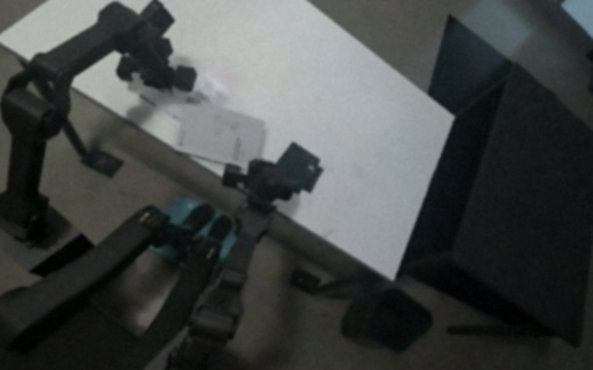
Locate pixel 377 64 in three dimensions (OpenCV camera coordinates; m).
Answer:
(0.328, -0.454, 1.364)

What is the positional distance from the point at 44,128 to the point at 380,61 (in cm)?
110.8

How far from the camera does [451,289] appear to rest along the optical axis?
1941mm

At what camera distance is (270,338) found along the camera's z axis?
1556mm

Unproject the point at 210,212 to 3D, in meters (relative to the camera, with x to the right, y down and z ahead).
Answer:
(-0.380, 0.141, 1.645)

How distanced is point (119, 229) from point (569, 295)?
1687mm

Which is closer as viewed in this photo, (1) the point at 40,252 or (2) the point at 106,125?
(1) the point at 40,252

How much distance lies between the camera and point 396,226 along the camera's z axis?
1.11m

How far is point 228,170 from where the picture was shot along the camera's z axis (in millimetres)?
898

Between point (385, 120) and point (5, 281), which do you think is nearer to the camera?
point (385, 120)

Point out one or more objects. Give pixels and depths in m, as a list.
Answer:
- dark bin (369, 313): 1.457 m
- white book (201, 122): 1.008 m

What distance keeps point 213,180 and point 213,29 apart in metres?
0.77

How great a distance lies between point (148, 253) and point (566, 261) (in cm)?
182.1

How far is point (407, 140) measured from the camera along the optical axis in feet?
4.17

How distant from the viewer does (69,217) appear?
1.54 meters

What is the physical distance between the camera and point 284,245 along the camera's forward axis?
5.747 feet

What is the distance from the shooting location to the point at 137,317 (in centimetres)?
145.2
